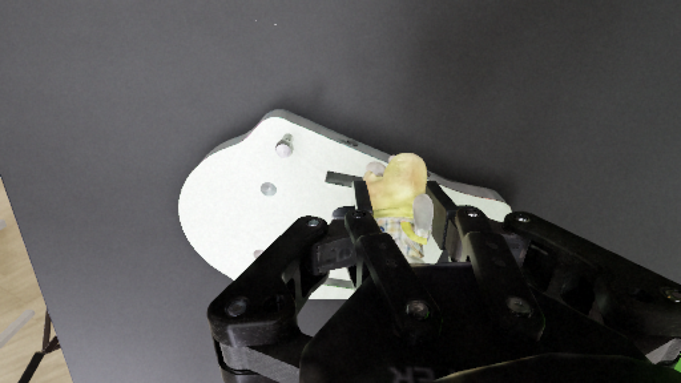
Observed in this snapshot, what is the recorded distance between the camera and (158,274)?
31.7 cm

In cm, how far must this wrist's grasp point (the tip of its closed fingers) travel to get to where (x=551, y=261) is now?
8.0

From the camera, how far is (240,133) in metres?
0.244

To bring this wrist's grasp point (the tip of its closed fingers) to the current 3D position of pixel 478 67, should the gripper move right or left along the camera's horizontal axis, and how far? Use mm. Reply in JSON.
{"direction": "right", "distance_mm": 71}

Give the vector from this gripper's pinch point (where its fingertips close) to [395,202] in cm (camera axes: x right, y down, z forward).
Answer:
(-0.3, 0.3, -2.5)

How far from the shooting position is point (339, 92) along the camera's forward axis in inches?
9.04

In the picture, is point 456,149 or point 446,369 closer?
point 446,369

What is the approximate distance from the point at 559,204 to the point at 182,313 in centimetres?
40.8

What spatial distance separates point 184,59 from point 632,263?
10.33 inches

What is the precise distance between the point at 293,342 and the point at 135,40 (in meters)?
0.231

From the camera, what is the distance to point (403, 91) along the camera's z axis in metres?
0.230

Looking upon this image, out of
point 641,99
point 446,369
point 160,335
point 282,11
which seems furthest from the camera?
point 160,335

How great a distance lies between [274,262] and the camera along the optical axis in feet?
0.325

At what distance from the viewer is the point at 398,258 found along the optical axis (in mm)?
93

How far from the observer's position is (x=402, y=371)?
0.221ft

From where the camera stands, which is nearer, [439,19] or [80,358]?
[439,19]

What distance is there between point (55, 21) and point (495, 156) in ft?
1.102

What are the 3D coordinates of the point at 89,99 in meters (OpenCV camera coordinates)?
(-0.187, -0.069, 0.228)

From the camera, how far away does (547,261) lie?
0.120 metres

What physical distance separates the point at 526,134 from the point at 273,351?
0.255m

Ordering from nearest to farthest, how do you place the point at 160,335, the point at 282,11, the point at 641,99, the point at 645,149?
1. the point at 282,11
2. the point at 641,99
3. the point at 645,149
4. the point at 160,335

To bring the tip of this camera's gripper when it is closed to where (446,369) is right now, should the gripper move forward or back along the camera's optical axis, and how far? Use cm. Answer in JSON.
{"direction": "back", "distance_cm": 10.7}

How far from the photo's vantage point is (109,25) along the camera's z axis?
0.672 feet

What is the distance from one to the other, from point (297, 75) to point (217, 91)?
61 mm

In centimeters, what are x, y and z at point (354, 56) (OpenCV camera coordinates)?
(1.0, -9.6, 21.7)

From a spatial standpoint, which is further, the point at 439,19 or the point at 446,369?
the point at 439,19

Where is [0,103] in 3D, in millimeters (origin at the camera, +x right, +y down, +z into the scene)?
(-254, -66, 228)
